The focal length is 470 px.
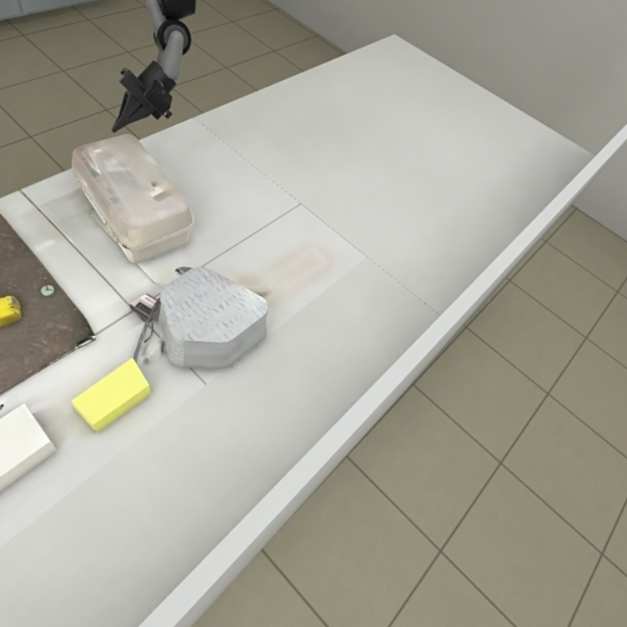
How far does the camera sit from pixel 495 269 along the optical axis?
76.2cm

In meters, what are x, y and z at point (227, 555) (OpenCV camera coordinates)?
(-0.084, 0.236, 0.462)

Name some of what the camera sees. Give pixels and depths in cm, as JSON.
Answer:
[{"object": "yellow box", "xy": [122, 395], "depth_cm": 78.7}, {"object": "grey polygonal block", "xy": [226, 320], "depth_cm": 84.2}, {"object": "plastic storage case", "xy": [122, 206], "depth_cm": 91.1}]

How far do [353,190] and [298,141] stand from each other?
22.8 cm

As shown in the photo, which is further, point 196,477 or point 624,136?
point 624,136

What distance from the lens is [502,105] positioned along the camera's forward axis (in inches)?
65.60

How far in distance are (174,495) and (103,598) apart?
0.162m

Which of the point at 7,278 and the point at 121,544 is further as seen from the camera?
the point at 7,278

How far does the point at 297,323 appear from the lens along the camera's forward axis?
0.989 m

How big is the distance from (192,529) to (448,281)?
777mm

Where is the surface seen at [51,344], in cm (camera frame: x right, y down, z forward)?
(-48.1, 5.7, 84.8)

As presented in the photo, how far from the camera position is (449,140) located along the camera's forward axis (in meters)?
1.481

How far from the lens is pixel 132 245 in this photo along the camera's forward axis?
3.029 feet

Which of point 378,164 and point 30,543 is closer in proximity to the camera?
point 30,543

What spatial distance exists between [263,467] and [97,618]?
1.025 feet

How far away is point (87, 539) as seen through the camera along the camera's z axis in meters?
0.698

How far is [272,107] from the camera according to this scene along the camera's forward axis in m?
1.394

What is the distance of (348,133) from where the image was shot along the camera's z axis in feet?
4.581
